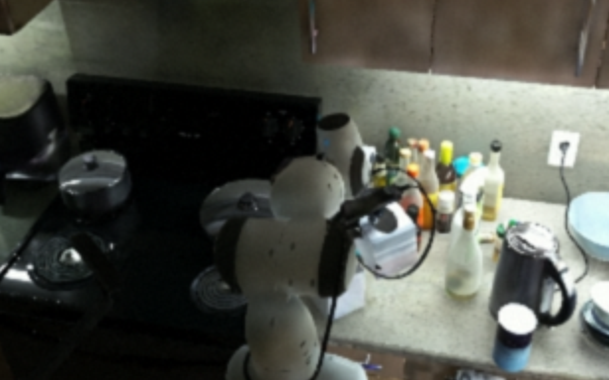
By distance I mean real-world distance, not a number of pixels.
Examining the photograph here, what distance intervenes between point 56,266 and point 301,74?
84.2 cm

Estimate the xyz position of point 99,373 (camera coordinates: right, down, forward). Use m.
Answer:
(-0.539, 0.480, 2.064)

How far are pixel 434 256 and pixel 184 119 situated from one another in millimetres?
802

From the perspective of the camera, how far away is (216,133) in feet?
7.16

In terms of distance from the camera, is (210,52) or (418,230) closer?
(418,230)

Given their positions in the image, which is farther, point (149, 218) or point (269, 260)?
point (149, 218)

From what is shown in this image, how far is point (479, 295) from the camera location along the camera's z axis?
1.97 metres

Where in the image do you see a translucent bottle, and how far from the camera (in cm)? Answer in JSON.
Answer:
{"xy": [465, 244], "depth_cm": 186.2}

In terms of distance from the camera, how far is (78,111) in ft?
7.42

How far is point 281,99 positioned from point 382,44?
0.48 m

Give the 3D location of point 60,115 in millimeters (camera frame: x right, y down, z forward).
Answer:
(-757, -231, 2378)

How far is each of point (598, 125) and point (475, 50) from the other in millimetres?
579

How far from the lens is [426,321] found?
1.92m

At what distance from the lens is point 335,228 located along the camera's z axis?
45.17 inches

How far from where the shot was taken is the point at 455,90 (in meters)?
2.06

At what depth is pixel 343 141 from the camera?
4.957 feet

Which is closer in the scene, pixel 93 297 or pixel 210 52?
pixel 93 297

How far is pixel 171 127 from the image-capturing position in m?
2.21
